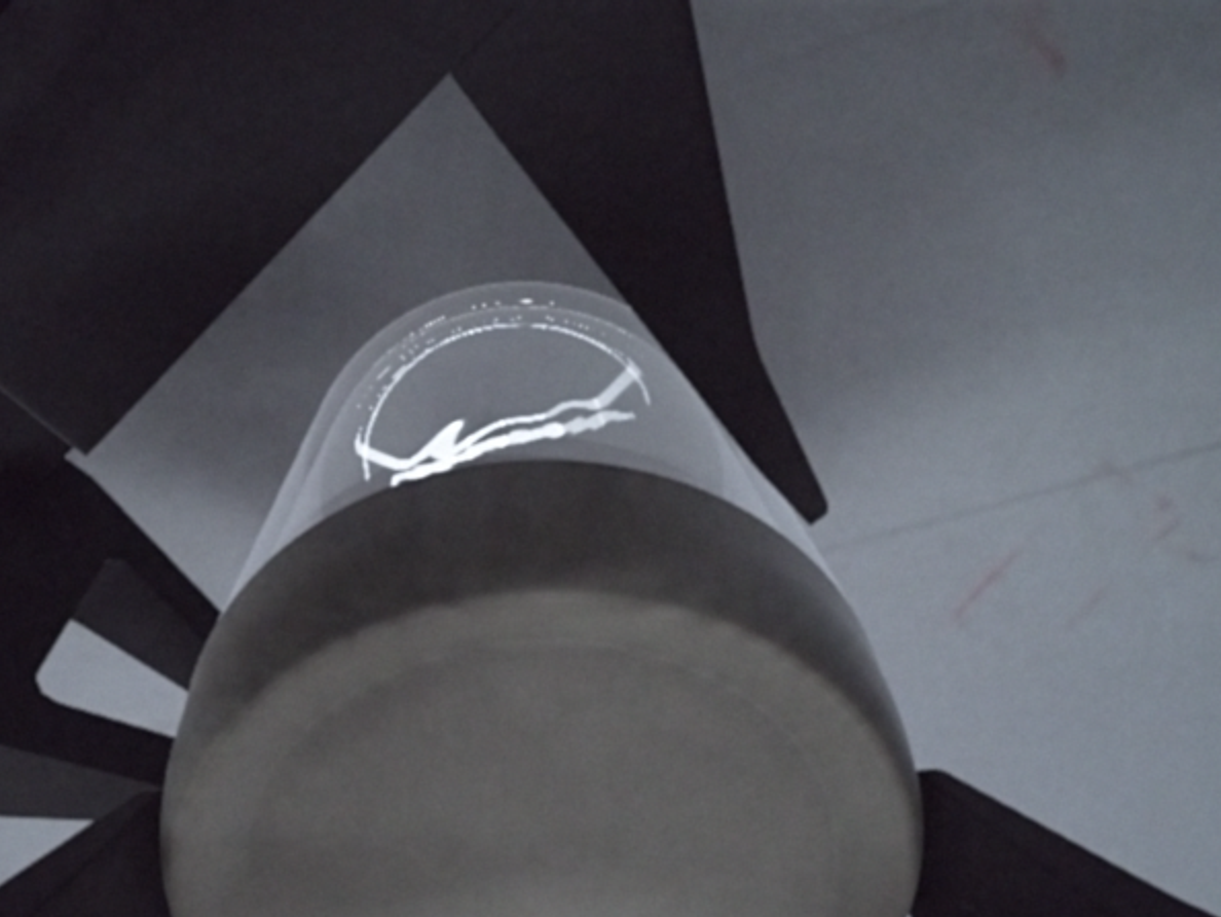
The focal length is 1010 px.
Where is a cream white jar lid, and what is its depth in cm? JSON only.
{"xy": [619, 864], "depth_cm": 10.6}
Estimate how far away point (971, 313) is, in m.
0.184
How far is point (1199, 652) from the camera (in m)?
0.220
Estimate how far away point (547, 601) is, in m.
0.087
